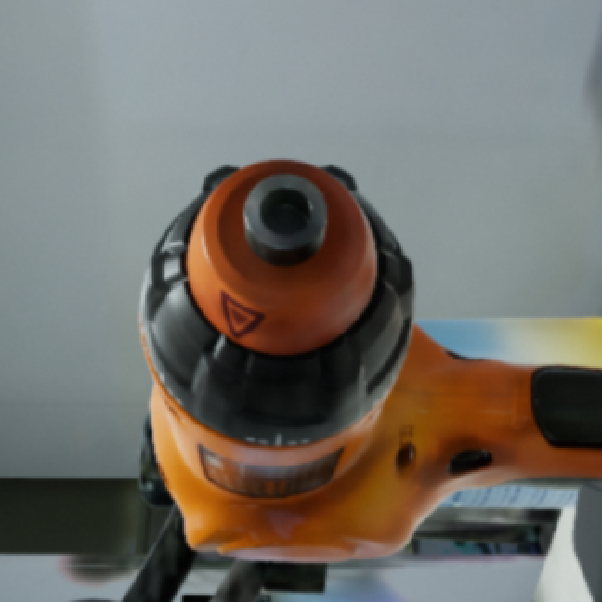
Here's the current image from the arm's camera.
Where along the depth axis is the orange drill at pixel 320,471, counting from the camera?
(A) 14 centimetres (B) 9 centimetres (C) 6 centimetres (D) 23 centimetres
D
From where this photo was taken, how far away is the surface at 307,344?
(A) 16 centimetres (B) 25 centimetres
A
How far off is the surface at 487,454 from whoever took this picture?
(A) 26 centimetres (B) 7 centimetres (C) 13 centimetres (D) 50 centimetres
A
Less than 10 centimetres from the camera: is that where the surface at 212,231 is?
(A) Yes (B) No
B
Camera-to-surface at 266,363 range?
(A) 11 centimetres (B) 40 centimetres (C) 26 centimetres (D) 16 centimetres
D
